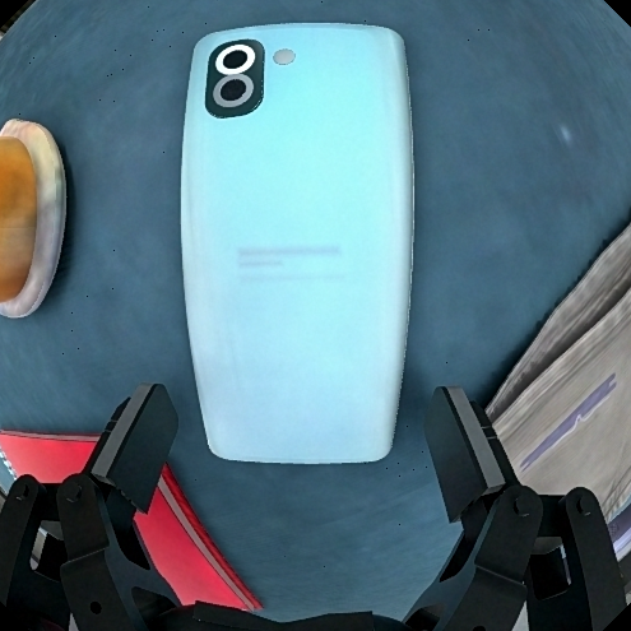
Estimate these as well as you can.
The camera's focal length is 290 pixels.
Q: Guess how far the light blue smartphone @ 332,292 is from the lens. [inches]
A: 3.4 inches.
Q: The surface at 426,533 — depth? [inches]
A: 5.2 inches.
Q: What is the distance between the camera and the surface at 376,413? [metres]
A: 0.097 metres.
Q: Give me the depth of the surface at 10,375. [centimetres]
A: 10.6 centimetres.
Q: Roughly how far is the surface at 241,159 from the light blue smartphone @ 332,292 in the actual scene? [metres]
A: 0.048 metres.
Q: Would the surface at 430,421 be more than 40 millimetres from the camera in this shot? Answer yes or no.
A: Yes.
